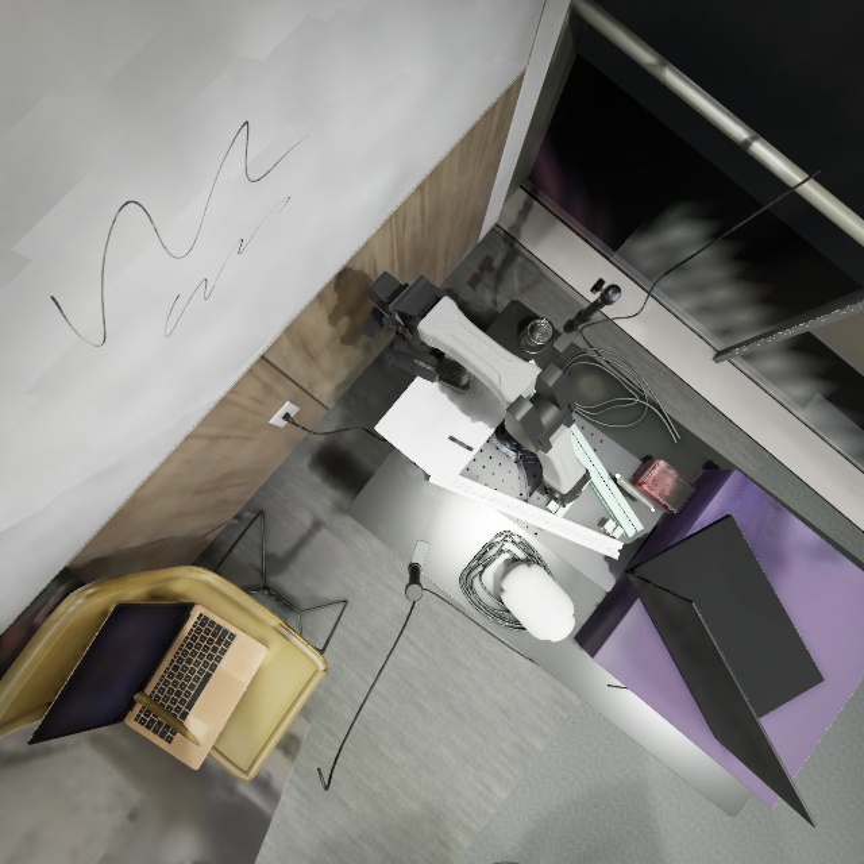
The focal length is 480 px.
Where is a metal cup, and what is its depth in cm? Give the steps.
Pixel: (537, 334)
Edges: (523, 349), (550, 322)
Apparent span = sqrt((550 - 523)**2 + (349 - 322)**2) = 38 px
Real span ~ 8.8 cm
Depth = focal length * real span / apparent span = 480 * 8.8 / 38 = 111.2 cm
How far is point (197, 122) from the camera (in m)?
0.517
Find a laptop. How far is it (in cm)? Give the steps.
Pixel: (747, 677)
Edges: (700, 710), (807, 650)
Apparent span = sqrt((807 - 700)**2 + (710 - 650)**2) = 123 px
Real span ~ 24.5 cm
Depth = focal length * real span / apparent span = 480 * 24.5 / 123 = 95.6 cm
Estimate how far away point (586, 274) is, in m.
2.039
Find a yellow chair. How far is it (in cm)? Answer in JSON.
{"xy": [77, 627], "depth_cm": 93.4}
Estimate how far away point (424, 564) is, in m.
1.054
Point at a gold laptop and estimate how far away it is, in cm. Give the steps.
Pixel: (184, 645)
Edges: (83, 654), (217, 739)
Apparent span = sqrt((217 - 83)**2 + (739 - 654)**2) = 159 px
Real span ~ 35.8 cm
Depth = focal length * real span / apparent span = 480 * 35.8 / 159 = 108.1 cm
